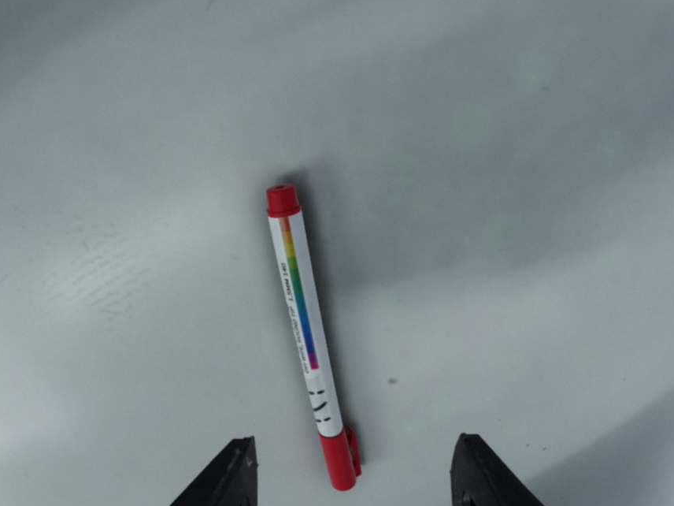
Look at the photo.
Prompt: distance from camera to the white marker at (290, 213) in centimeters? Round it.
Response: Approximately 12 centimeters

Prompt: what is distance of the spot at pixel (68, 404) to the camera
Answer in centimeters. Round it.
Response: Approximately 15 centimeters

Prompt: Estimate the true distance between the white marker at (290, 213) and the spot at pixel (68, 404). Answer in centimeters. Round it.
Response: Approximately 14 centimeters

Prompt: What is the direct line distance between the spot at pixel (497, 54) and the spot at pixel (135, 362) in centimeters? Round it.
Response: Approximately 17 centimeters

